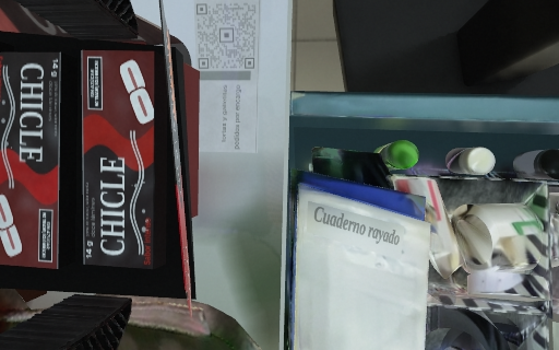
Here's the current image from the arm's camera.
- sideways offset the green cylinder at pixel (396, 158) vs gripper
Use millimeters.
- Right 143 mm
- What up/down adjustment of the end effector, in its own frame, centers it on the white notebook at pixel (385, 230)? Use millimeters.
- Down 44 mm
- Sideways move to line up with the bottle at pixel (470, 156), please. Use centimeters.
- Right 19.9 cm
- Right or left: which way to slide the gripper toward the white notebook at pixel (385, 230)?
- Right
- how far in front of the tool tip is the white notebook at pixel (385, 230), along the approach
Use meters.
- 0.129 m
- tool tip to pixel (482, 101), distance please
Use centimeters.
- 24.0 cm
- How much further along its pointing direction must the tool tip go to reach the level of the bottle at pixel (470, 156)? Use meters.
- 0.151 m
